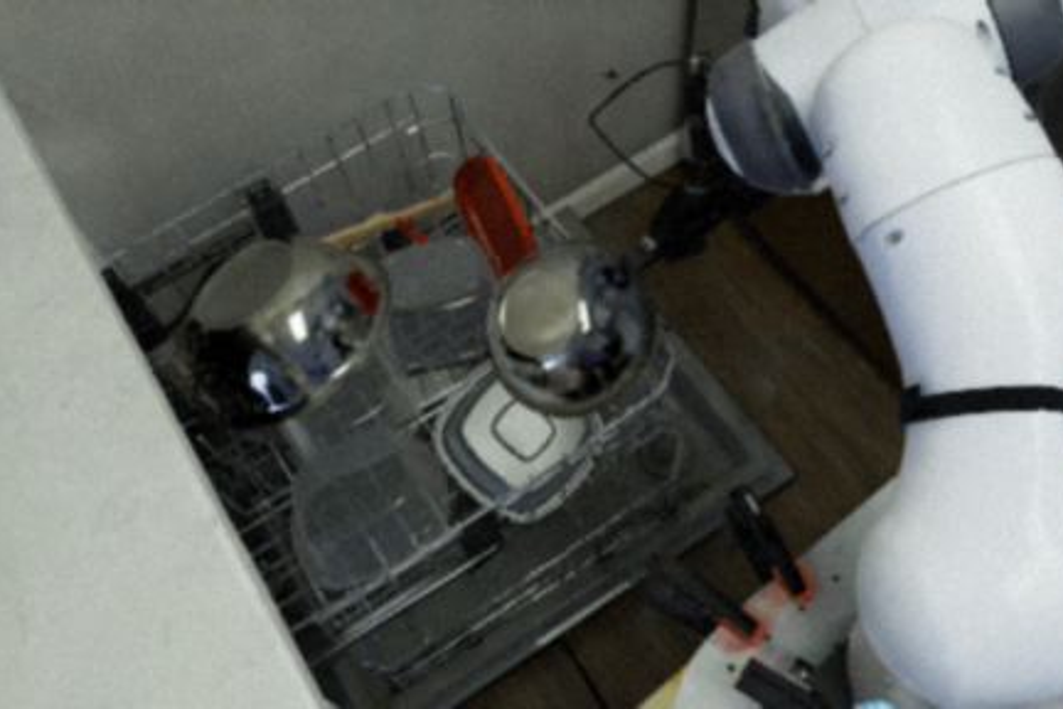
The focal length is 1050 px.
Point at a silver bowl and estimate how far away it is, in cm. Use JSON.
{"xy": [542, 348], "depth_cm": 107.7}
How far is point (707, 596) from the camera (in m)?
0.878
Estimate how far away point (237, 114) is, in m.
1.343
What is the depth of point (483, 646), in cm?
148.5
